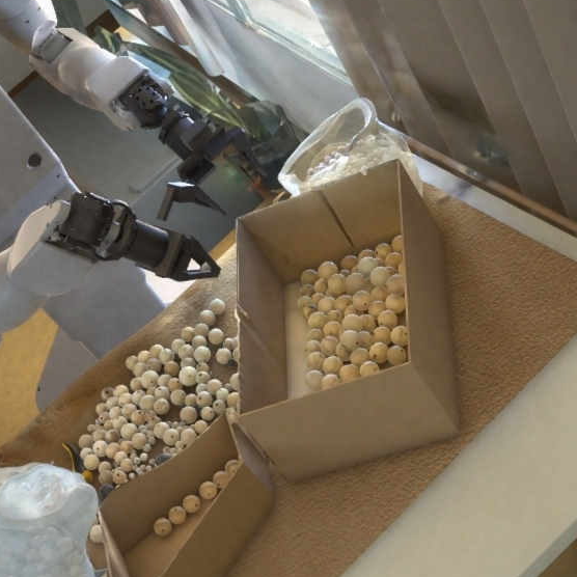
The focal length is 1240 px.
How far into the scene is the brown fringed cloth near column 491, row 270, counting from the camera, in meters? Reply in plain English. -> The brown fringed cloth near column 491, row 270 sits 1.82 meters from the camera.
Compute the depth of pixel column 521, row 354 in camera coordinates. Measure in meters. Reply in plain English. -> The distance from the camera to pixel column 521, row 354 is 1.70 meters.
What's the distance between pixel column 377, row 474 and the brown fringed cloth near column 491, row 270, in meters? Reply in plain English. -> The vector from pixel column 377, row 474 to the brown fringed cloth near column 491, row 270 has a length of 0.36 meters.
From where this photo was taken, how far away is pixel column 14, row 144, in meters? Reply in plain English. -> As far as I can tell, pixel column 14, row 144 is 1.96 meters from the camera.
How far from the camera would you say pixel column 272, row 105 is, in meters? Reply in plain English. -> Along the camera's viewing axis, pixel column 272, row 105 is 3.29 meters out.
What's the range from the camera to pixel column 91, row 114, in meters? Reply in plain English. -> The z-distance from the camera to pixel column 91, row 114 is 3.50 meters.
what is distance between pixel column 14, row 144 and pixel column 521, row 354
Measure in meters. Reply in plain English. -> A string stretched from pixel column 14, row 144 to pixel column 521, row 354 would measure 0.86 meters.
